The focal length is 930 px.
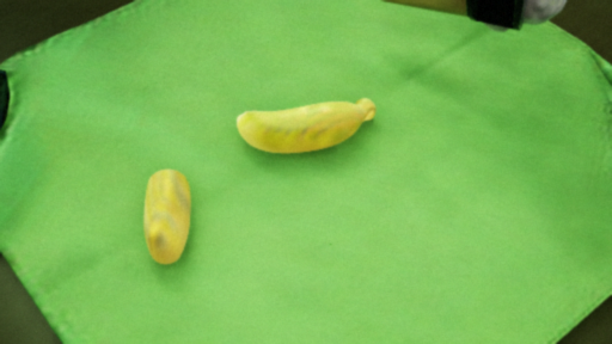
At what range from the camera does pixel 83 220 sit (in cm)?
40.3

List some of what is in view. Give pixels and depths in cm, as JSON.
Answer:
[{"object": "yellow banana", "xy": [319, 129], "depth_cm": 41.5}]

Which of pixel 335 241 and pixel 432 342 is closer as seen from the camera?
pixel 432 342

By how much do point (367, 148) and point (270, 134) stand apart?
0.047m

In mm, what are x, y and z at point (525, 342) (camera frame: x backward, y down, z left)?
(-357, 65, -84)

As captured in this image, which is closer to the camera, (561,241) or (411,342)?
(411,342)

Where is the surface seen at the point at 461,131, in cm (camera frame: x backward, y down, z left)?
(-43.6, -1.9, -7.3)

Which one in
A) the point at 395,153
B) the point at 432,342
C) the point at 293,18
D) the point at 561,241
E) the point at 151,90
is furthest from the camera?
the point at 293,18

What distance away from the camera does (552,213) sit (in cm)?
40.1

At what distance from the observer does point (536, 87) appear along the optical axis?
456mm

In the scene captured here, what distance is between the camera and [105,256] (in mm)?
389

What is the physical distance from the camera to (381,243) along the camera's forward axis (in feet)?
1.285

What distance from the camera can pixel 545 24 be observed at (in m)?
0.488

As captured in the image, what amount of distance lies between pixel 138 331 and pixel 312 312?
0.068 metres

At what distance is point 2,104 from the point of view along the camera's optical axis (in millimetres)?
444

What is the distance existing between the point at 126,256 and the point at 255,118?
0.084 metres

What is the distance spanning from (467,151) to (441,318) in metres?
0.094

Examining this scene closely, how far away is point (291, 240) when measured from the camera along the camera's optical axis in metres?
0.393
